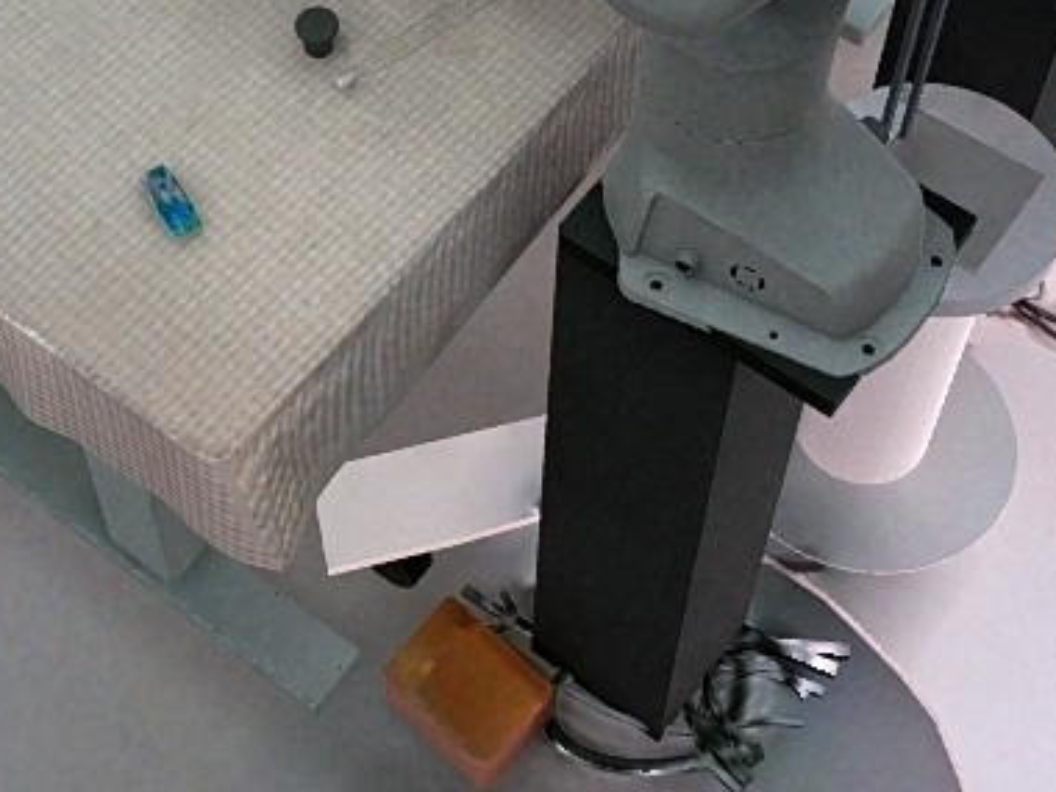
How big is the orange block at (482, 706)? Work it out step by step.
Actual span ~ 14.0 cm
Edges: (408, 639), (527, 747)
Apparent span = sqrt((527 - 408)**2 + (747 - 639)**2) = 161 px
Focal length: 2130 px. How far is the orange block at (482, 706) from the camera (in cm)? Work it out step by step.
Distance = focal length * actual span / apparent span = 2130 * 14.0 / 161 = 185.2 cm
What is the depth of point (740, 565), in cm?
177.3
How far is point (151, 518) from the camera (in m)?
1.891
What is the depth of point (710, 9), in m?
1.046
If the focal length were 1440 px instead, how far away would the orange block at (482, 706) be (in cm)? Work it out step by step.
Distance = focal length * actual span / apparent span = 1440 * 14.0 / 161 = 125.2 cm
